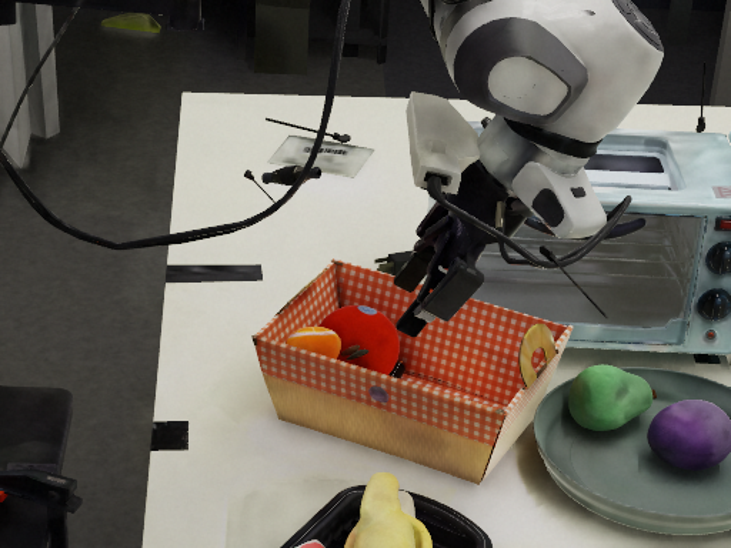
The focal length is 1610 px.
Estimate depth: the green fruit located at 597,411. (Unit: feet) -> 5.1
Which one is more in the foreground, point 187,311 or the purple toy fruit located at 704,424? -> purple toy fruit located at 704,424
Now determine: point 630,4 or point 437,386, which is farther from the camera? -> point 437,386
What's the z-distance of point 681,487 from the camera? (Unit: feet) -> 5.0
